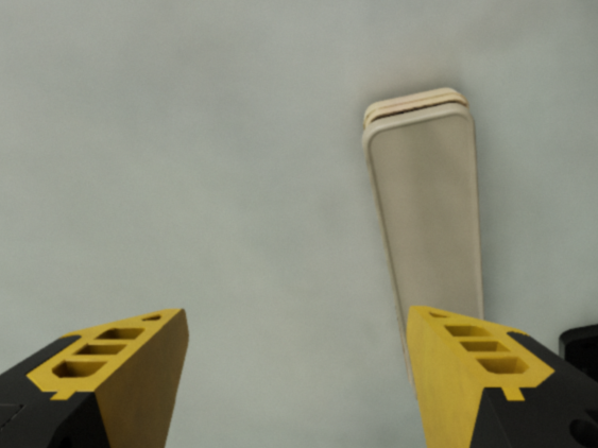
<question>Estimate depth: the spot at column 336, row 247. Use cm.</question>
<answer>31.2</answer>
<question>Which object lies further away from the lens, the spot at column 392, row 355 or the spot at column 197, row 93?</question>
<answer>spot at column 392, row 355</answer>
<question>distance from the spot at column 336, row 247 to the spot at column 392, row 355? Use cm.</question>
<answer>12.0</answer>
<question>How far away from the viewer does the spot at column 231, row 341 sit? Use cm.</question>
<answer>37.2</answer>
